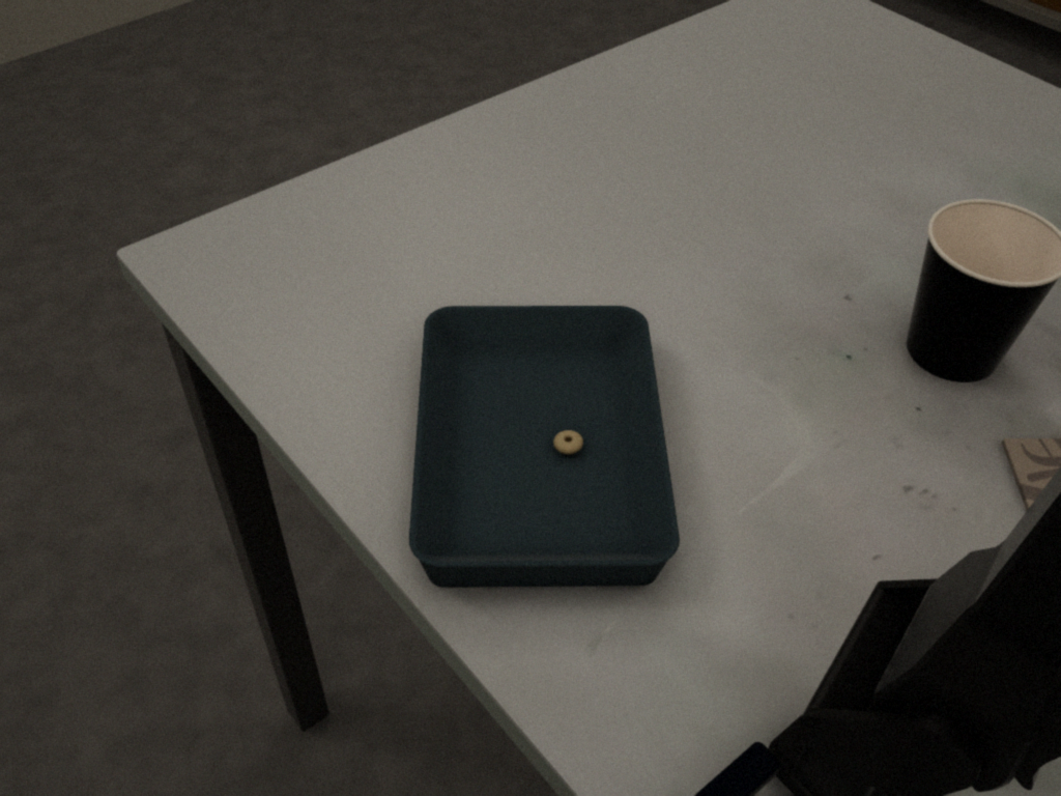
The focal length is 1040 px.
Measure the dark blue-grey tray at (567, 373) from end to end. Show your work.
True size ≈ 15.0 cm
Edges: (415, 446), (666, 446)
Size in the image = 666 − 415 = 251 px
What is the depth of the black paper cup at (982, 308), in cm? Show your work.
True size ≈ 12.2 cm
Edges: (969, 382), (1003, 202)
Size in the image = √((1003 − 969)² + (382 − 202)²) = 183 px
Depth = focal length × true size / size in the image = 1040 × 12.2 / 183 = 69.3 cm
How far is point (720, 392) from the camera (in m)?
0.705
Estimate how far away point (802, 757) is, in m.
0.486
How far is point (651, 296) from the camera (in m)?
0.771
